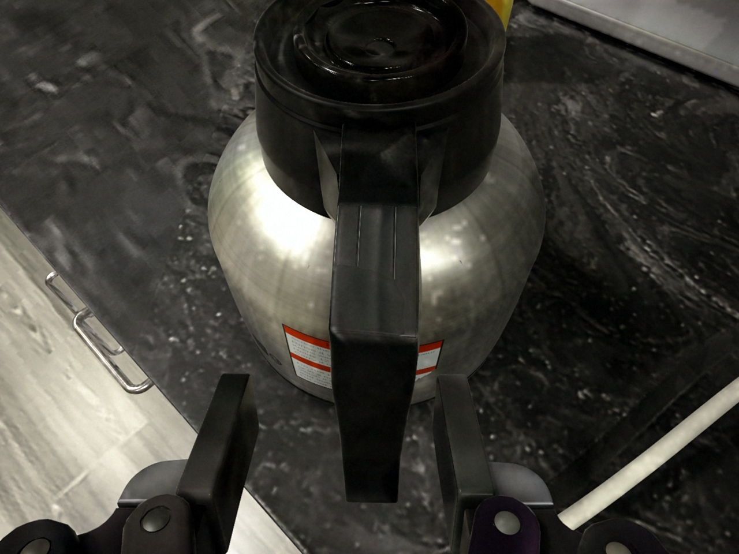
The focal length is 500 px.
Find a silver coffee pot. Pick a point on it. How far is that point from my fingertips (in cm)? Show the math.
Where the fingertips would meet: pixel (345, 392), depth ≈ 13.7 cm
Silver coffee pot: pixel (331, 227), depth ≈ 19.0 cm
Ahead = object depth − fingertip depth = 19.0 − 13.7 = 5.3 cm
Right of the fingertips ≈ -0.8 cm
Down from the fingertips ≈ -5.1 cm
Straight-line distance = √(ahead² + right² + down²) = √(5.3² + (-0.8)² + (-5.1)²) = 7.4 cm
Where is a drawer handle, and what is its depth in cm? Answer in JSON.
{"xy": [144, 388], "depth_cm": 40.8}
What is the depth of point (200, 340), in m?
0.296
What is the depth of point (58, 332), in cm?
123.0
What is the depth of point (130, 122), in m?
0.409
